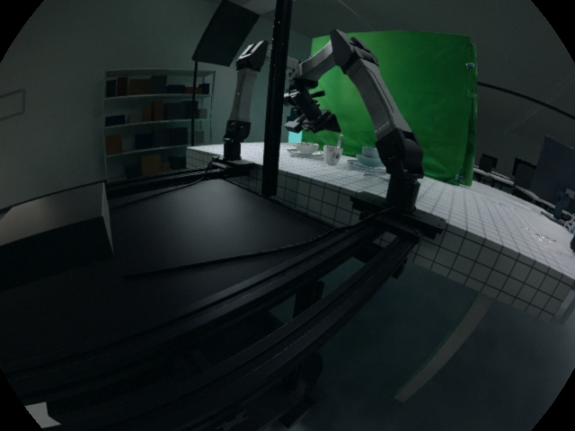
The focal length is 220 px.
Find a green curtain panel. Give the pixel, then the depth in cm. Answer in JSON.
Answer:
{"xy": [447, 127], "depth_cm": 80.7}

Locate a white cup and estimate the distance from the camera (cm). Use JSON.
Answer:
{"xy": [336, 153], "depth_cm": 81.3}

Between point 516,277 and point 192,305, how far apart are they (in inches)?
23.25

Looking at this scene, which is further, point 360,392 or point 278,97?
point 360,392

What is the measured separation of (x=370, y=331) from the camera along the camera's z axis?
0.974m

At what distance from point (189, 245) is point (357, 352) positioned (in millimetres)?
919

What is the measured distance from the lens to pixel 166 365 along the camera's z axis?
11.06 inches

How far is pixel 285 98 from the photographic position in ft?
2.329

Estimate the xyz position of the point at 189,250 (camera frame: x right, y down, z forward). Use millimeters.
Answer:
(-149, 54, 314)

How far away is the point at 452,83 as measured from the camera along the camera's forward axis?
2.377 ft

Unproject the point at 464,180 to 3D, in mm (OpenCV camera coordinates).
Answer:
(859, -168, 845)

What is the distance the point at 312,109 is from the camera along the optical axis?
668 millimetres

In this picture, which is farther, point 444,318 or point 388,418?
point 444,318

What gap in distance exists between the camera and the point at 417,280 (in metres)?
1.364

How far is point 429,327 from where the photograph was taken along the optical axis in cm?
96.6

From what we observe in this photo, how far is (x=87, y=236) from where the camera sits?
0.747ft

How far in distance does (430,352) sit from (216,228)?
1.150 metres

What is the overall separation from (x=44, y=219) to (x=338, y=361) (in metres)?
1.068

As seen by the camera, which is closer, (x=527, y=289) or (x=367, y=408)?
(x=527, y=289)
